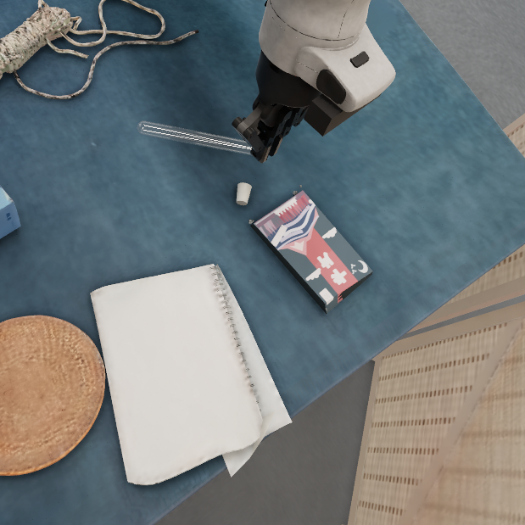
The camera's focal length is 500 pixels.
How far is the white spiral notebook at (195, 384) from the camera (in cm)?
55.0
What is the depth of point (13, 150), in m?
0.631
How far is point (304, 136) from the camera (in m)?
0.780
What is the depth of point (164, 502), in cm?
51.1
